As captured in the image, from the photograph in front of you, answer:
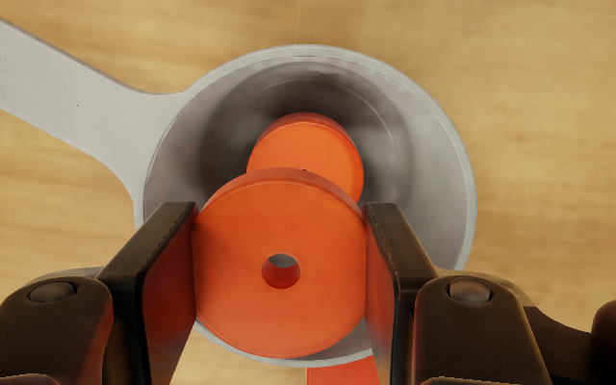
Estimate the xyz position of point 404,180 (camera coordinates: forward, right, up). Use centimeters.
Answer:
(18.2, 3.4, 0.4)

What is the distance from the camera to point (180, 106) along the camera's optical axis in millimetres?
122

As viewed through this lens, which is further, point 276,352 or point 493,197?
point 493,197

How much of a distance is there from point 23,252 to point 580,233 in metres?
0.21

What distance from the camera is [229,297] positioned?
0.10m

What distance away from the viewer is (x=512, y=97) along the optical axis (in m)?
0.18

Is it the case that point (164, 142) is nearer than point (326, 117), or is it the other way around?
point (164, 142)

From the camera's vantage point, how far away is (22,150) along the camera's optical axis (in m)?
0.19

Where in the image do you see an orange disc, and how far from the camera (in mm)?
[316, 230], 96 mm

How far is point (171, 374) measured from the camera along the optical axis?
83mm

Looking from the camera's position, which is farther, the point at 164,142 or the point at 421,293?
the point at 164,142

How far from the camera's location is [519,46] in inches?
6.91

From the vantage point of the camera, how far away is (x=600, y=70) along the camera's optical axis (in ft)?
0.58

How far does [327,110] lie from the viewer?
17.9 cm

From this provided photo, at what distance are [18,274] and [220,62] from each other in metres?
0.12

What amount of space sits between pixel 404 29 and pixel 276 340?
0.12 m

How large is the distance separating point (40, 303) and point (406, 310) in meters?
0.04

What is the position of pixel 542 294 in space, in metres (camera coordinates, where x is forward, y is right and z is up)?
(0.204, 0.092, -0.040)
